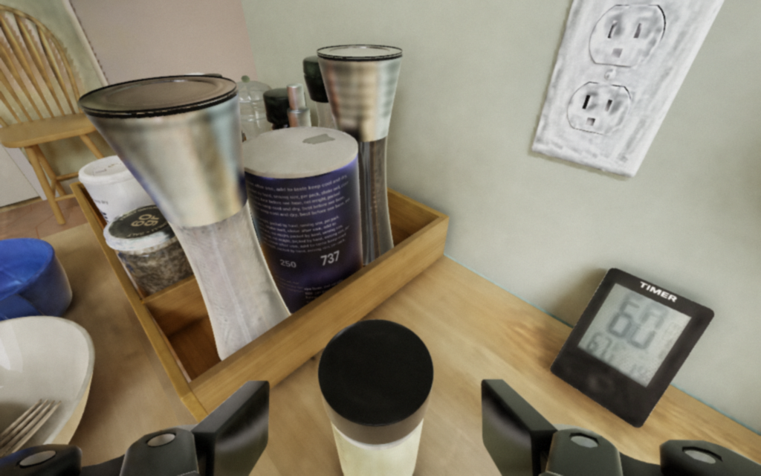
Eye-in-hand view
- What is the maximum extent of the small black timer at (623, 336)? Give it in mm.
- I'd say 89 millimetres.
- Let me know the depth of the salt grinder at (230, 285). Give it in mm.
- Maybe 202 millimetres.
